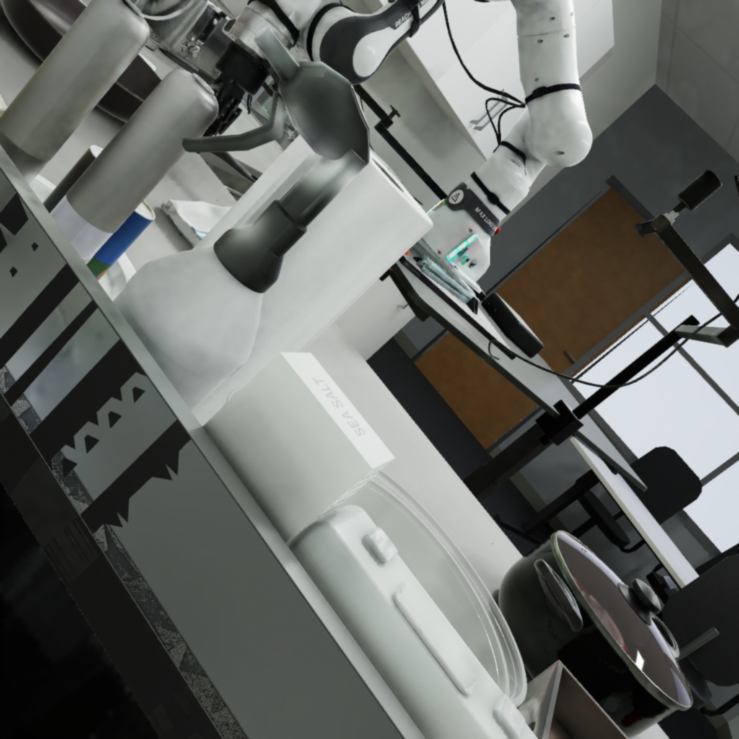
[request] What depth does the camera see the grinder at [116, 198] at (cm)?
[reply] 60 cm
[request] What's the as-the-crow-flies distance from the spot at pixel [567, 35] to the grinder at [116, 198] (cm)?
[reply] 107 cm
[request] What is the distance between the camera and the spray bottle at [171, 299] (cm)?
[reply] 48 cm
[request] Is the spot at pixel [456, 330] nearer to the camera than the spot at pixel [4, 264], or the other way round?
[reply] The spot at pixel [4, 264]
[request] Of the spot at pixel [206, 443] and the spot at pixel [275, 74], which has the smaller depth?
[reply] The spot at pixel [206, 443]
